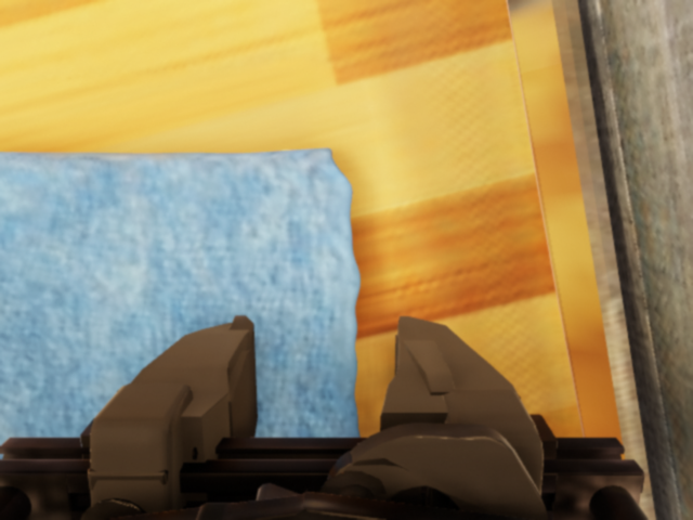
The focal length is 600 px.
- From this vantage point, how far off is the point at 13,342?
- 5.5 inches.
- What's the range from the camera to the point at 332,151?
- 5.5 inches.
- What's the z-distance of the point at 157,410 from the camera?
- 3.5 inches.
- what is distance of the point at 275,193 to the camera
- 5.3 inches.
